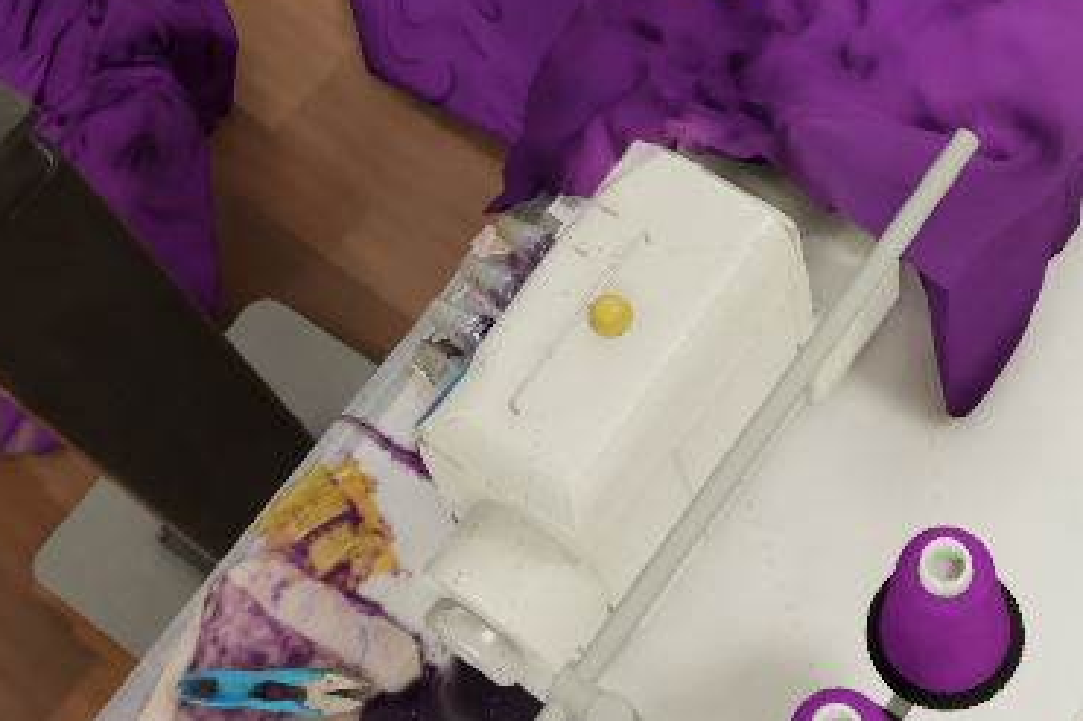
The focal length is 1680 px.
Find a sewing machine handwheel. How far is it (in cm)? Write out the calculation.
Position in the image: (462, 629)
Edge pixels: (432, 608), (520, 673)
Size in the image = √((520 - 432)² + (673 - 608)²) = 109 px
Real size ≈ 6.4 cm
Distance = focal length · real size / size in the image = 1680 · 6.4 / 109 = 98.6 cm
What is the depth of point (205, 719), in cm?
110.6
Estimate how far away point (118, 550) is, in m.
1.931
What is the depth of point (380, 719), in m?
1.090
